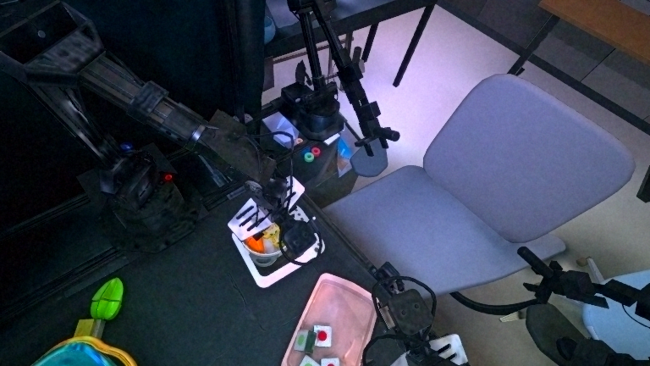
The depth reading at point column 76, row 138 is 46.1 cm.
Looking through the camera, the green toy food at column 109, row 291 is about 57.4 cm away.
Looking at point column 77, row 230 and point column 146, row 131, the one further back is point column 146, row 131.
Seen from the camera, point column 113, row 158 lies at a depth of 51.8 cm.
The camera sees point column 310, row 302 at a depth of 64.6 cm.
